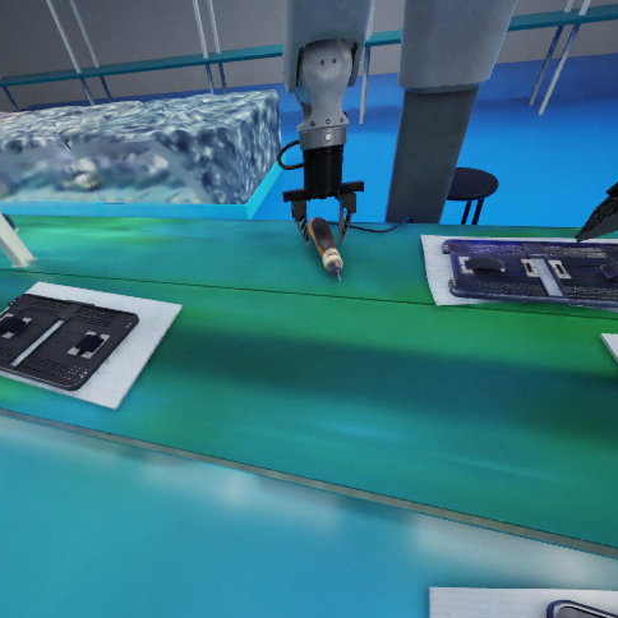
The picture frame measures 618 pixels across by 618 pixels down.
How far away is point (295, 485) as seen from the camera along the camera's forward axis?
0.310 m

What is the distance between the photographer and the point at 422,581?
0.253 metres

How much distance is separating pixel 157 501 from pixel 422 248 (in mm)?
598

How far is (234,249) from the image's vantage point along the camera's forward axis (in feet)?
2.221

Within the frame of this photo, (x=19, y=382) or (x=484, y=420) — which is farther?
(x=19, y=382)

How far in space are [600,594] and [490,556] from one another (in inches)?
2.92

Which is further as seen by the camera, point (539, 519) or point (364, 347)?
point (364, 347)

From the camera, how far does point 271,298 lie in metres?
0.554

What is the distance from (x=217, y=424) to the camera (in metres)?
0.367

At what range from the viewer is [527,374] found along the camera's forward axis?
1.390 ft

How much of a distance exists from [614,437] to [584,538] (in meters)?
0.126

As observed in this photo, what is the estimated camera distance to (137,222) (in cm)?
79.8

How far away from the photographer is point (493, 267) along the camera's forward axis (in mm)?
564

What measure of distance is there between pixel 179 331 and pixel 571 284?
61.3 cm

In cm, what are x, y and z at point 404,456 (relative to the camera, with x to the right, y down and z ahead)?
(10.0, 16.6, 34.0)

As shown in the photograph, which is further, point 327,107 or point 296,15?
point 327,107

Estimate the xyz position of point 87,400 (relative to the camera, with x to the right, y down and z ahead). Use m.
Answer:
(-0.308, 0.130, 0.388)
